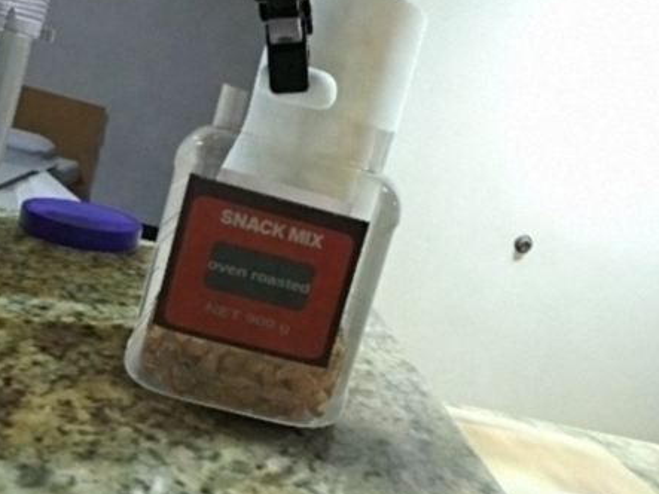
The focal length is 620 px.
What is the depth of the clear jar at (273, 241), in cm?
32.5
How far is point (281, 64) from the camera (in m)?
0.332
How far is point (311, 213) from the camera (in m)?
0.318
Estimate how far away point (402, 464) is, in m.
0.335
